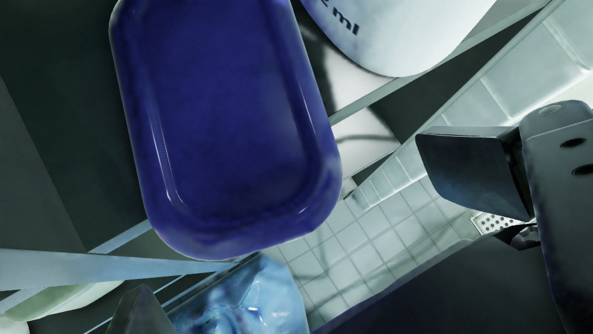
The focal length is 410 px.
Q: Compared with the spot at (551, 80), is the spot at (447, 98) farther from the camera? (yes/no)
A: Yes
Q: Range to the spot at (194, 279)?
A: 61.0 centimetres
Q: nearer the camera? the spot at (175, 182) or the spot at (571, 199)
A: The spot at (571, 199)
